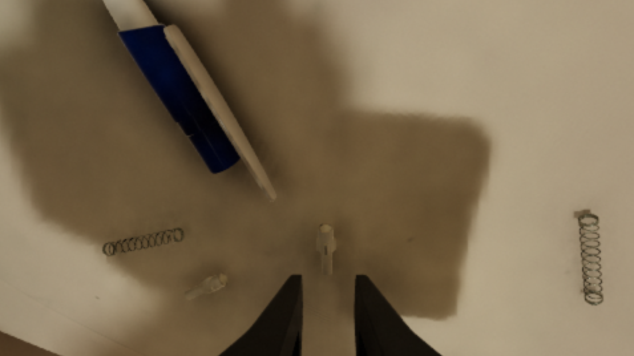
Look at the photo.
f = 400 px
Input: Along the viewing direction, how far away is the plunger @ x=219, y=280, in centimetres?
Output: 13.0 cm
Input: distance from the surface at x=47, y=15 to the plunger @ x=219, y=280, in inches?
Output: 3.4 in
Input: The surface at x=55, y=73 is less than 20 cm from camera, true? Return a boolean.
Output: true
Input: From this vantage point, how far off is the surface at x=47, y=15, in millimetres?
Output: 101 mm
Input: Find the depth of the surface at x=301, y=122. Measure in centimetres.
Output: 10.4 cm
